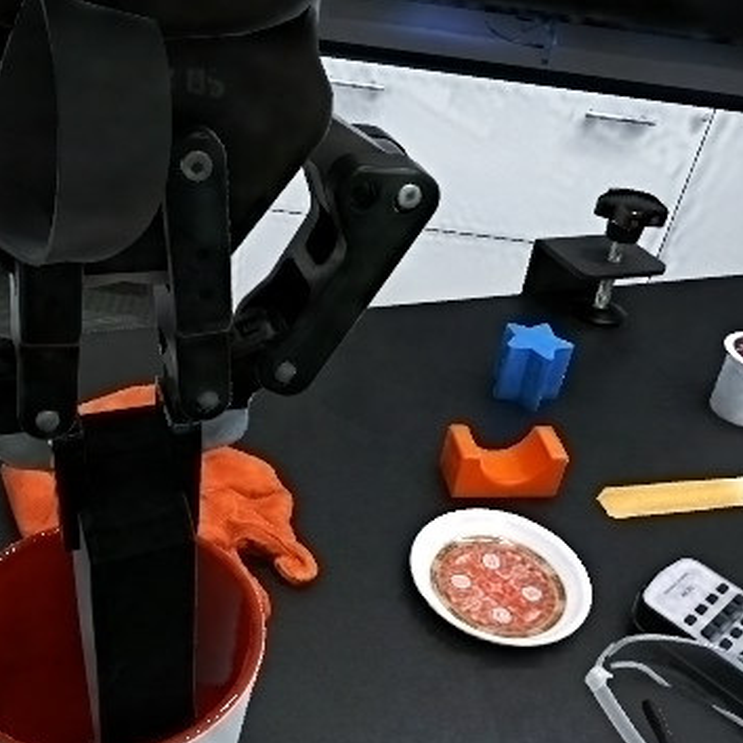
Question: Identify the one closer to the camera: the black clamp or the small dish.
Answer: the small dish

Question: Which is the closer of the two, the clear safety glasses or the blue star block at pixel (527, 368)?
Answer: the clear safety glasses

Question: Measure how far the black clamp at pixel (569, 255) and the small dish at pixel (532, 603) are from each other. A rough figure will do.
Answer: 12 in

